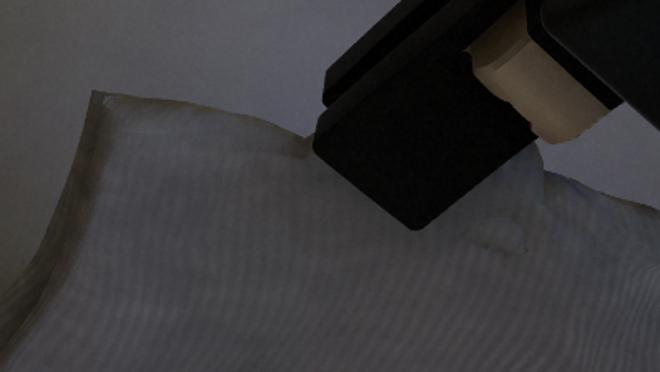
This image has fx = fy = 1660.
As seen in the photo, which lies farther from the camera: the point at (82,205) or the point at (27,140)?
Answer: point at (27,140)
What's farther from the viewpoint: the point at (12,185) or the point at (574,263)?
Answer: point at (12,185)
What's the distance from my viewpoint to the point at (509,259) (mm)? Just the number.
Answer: 252
